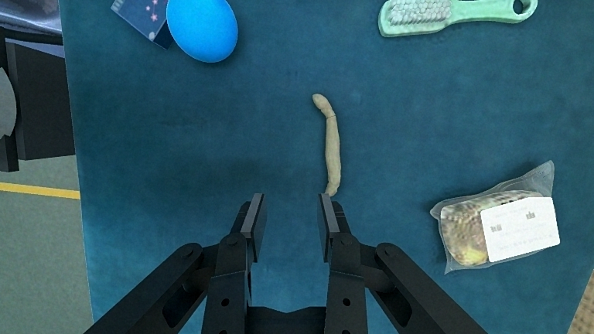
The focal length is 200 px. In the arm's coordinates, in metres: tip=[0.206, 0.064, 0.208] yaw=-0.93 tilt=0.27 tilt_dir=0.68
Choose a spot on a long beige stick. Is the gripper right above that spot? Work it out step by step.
Long beige stick: at (332, 131)
Going straight down, the gripper lands at: (295, 171)
Gap right in the picture ≈ 0.043 m
Gap up in the picture ≈ 0.049 m
Picture right, in the arm's axes = (cos(yaw), sin(yaw)) = (cos(-0.93), sin(-0.93)) = (0.598, -0.802)
Picture up, in the arm's axes = (-sin(yaw), cos(yaw)) = (0.802, 0.598)
Move = gap right × picture right + gap up × picture up = 0.043 × (0.598, -0.802) + 0.049 × (0.802, 0.598) = (0.065, -0.005) m
Goal = tip + move = (0.206, 0.064) + (0.065, -0.005) = (0.271, 0.059) m
Length of the move = √(0.065² + (-0.005)²) = 0.065 m
Lined up (within 0.02 m)? 0.065 ≥ 0.02, so no
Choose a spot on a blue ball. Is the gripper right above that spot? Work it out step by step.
Blue ball: at (196, 25)
Going straight down, the gripper lands at: (295, 171)
Gap right in the picture ≈ -0.085 m
Gap up in the picture ≈ 0.139 m
Picture right, in the arm's axes = (cos(yaw), sin(yaw)) = (cos(-0.93), sin(-0.93)) = (0.598, -0.802)
Picture up, in the arm's axes = (-sin(yaw), cos(yaw)) = (0.802, 0.598)
Move = gap right × picture right + gap up × picture up = -0.085 × (0.598, -0.802) + 0.139 × (0.802, 0.598) = (0.061, 0.151) m
Goal = tip + move = (0.206, 0.064) + (0.061, 0.151) = (0.267, 0.215) m
Length of the move = √(0.061² + 0.151²) = 0.163 m
Lined up (within 0.02 m)? 0.163 ≥ 0.02, so no
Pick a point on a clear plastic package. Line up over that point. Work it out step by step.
Clear plastic package: at (493, 233)
Going straight down, the gripper lands at: (295, 171)
Gap right in the picture ≈ 0.227 m
Gap up in the picture ≈ -0.065 m
Picture right, in the arm's axes = (cos(yaw), sin(yaw)) = (cos(-0.93), sin(-0.93)) = (0.598, -0.802)
Picture up, in the arm's axes = (-sin(yaw), cos(yaw)) = (0.802, 0.598)
Move = gap right × picture right + gap up × picture up = 0.227 × (0.598, -0.802) + (-0.065) × (0.802, 0.598) = (0.084, -0.221) m
Goal = tip + move = (0.206, 0.064) + (0.084, -0.221) = (0.290, -0.157) m
Length of the move = √(0.084² + (-0.221)²) = 0.236 m
Lined up already (within 0.02 m)? 0.236 ≥ 0.02, so no
